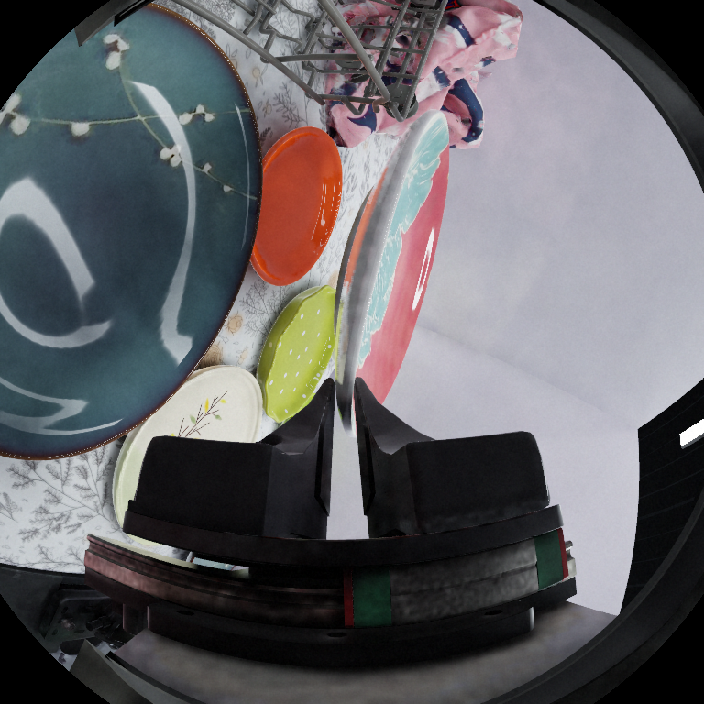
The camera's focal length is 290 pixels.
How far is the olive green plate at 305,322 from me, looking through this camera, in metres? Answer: Estimated at 0.376 metres.
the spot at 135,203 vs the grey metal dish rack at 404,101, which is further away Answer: Probably the grey metal dish rack at 404,101.
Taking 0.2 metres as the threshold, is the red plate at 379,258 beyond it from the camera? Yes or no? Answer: No
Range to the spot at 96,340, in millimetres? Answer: Roughly 115 millimetres from the viewpoint.
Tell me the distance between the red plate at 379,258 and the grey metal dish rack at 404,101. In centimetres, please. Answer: Somewhere around 17.9 centimetres.
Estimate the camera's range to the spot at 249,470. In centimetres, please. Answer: That's 3.3 centimetres.
